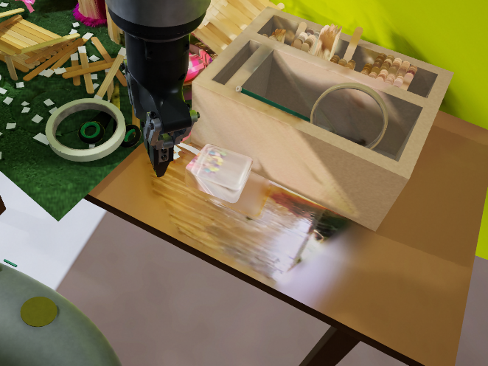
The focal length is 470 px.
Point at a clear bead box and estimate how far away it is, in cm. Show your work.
Pixel: (207, 169)
Edges: (191, 160), (246, 182)
Size in pixels = √((246 - 191)² + (182 - 160)²) = 59 px
Real size ≈ 6.9 cm
Distance from the camera = focal length × real size / size in pixels = 470 × 6.9 / 59 = 55.0 cm
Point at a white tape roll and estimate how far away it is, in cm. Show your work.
Pixel: (120, 129)
Edges: (45, 129), (126, 129)
Size in pixels = 126 - 45 = 81 px
Real size ≈ 9.8 cm
Distance from the camera = focal length × real size / size in pixels = 470 × 9.8 / 81 = 56.9 cm
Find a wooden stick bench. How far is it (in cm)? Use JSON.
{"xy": [18, 46], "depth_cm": 67.3}
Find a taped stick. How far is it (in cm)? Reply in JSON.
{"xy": [106, 85], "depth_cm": 64.0}
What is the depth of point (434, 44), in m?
0.598
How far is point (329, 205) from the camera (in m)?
0.551
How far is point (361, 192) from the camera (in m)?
0.507
